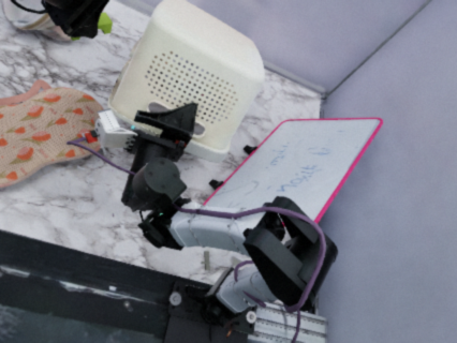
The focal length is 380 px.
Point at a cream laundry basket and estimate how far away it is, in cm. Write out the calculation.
Position in the image: (168, 24)
Edge pixels: (132, 49), (248, 108)
Apparent size = sqrt((248 - 132)^2 + (108 - 49)^2) = 130 px
True size: about 24.3 cm
Distance = focal length * true size / apparent size = 380 * 24.3 / 130 = 71.0 cm
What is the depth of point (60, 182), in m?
0.81
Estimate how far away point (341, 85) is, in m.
1.27
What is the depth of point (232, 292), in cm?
64.7
